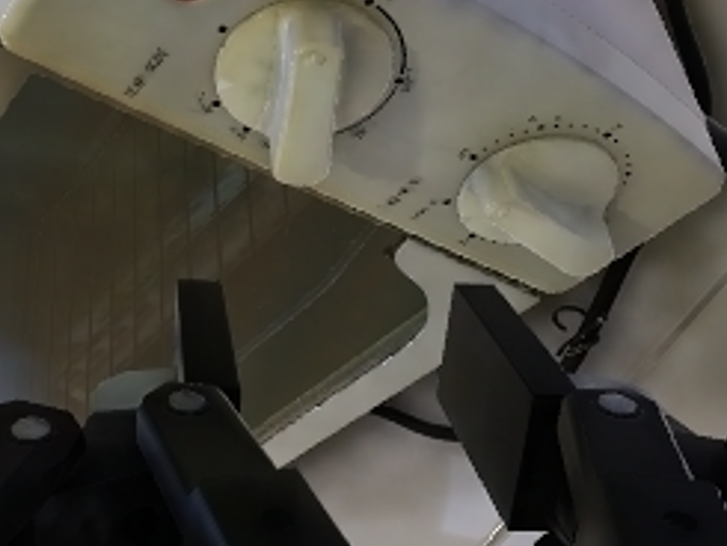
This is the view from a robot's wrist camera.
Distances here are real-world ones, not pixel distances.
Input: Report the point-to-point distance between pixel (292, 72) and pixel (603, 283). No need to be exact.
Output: 6 in.
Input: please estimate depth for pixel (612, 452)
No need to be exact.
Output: 5 in.
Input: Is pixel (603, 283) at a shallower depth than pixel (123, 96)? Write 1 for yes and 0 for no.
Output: 0
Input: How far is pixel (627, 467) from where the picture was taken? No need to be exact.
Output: 5 in.
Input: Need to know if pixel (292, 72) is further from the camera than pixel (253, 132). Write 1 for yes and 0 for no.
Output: 0
